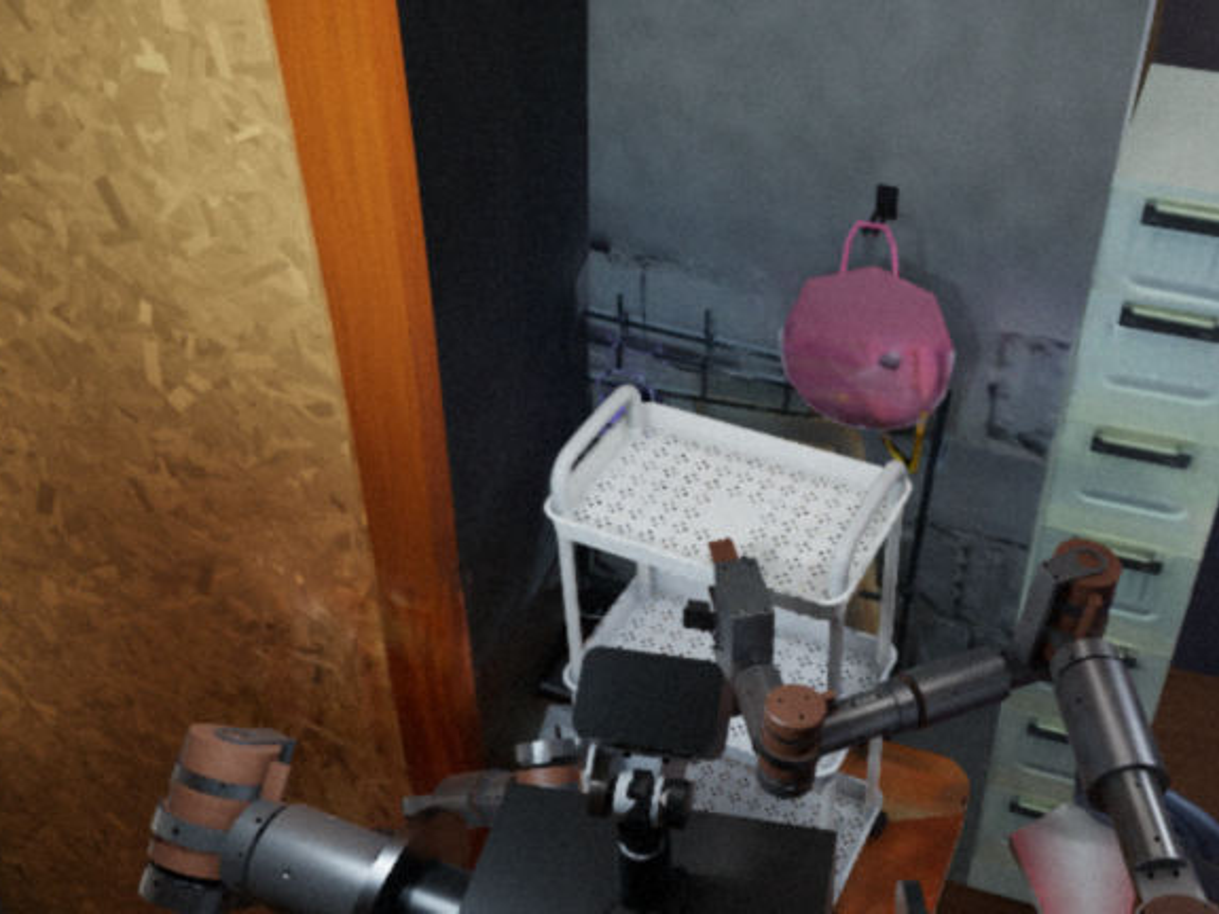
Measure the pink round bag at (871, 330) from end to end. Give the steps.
Actual size ≈ 22.7 cm
Endpoints: (804, 287), (947, 380)
Size in the image = √((947 − 804)² + (380 − 287)²) = 171 px
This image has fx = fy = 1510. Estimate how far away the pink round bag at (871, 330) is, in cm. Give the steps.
Depth = focal length × actual size / size in the image = 1510 × 22.7 / 171 = 200.5 cm
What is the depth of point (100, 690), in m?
2.185
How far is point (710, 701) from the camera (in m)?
1.117
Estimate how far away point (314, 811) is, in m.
1.349
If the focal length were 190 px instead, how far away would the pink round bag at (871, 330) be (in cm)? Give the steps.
Depth = focal length × actual size / size in the image = 190 × 22.7 / 171 = 25.2 cm
